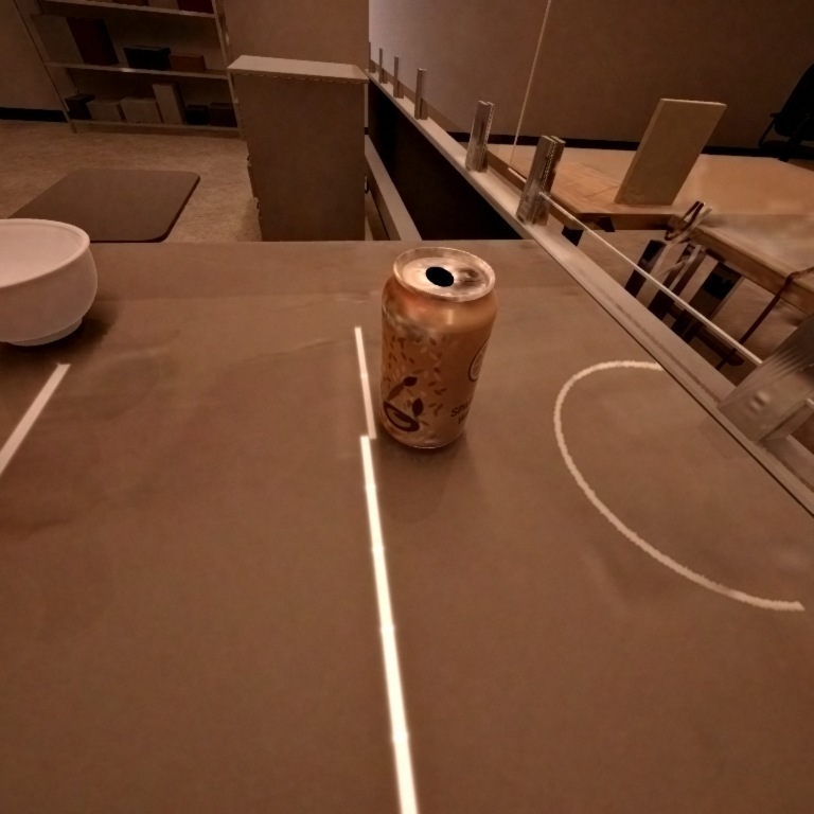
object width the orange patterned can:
6.0 centimetres.
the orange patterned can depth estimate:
20.8 centimetres.
